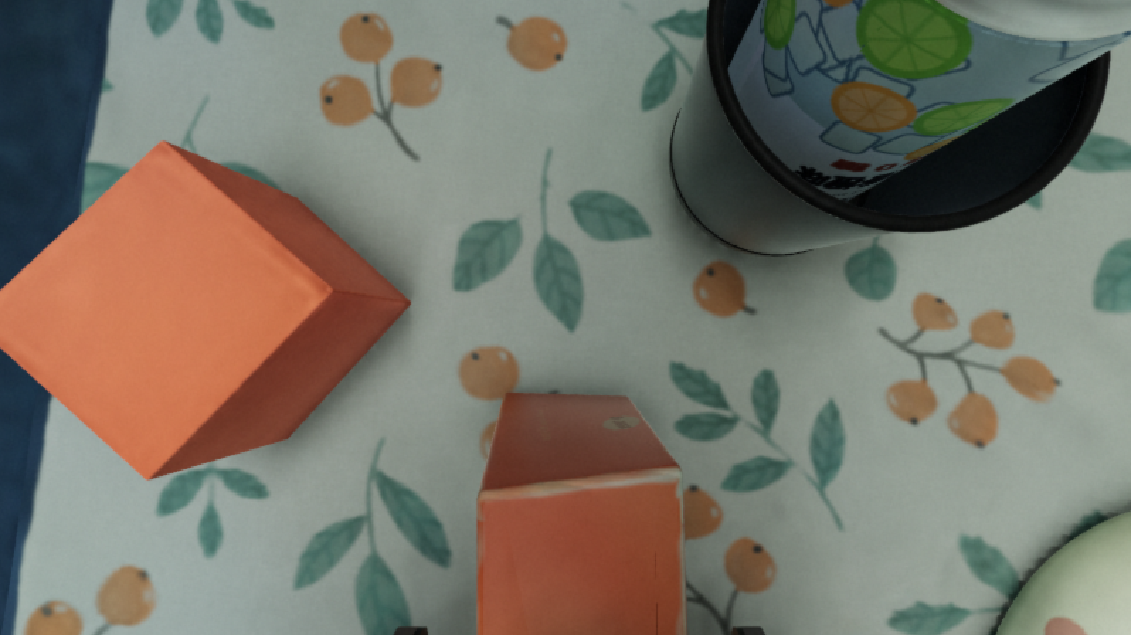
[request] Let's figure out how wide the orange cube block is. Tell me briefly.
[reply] The orange cube block is approximately 3.6 in in width.
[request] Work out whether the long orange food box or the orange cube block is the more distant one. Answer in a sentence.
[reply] Between the long orange food box and the orange cube block, the object deeper in the scene is the orange cube block.
